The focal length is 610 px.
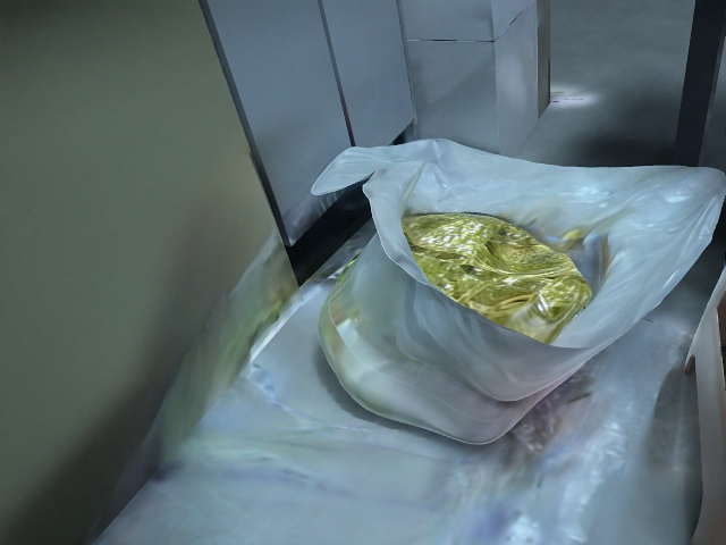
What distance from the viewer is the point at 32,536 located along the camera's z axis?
73.4 cm

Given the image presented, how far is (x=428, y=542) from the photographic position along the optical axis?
0.73m

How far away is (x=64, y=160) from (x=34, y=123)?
0.05 metres

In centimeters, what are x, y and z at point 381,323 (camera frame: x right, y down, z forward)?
(2.5, 6.7, 81.8)

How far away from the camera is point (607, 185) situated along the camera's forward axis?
97.2 centimetres

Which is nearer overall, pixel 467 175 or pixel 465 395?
pixel 465 395

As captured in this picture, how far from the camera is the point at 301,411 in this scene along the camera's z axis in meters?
0.92

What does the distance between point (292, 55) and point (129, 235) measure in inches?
15.13

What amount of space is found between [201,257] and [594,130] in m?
0.94

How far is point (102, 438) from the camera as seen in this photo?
2.596 ft

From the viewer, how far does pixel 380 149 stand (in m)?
1.12

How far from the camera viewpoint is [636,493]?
28.59 inches

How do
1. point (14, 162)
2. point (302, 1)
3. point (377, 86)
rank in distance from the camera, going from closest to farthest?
point (14, 162)
point (302, 1)
point (377, 86)

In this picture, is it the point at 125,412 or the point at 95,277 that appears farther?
the point at 125,412

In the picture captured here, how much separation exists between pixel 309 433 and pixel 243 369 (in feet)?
0.60

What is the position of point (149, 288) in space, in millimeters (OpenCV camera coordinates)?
(-280, 22, 804)

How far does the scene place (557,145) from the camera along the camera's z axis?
134.1cm
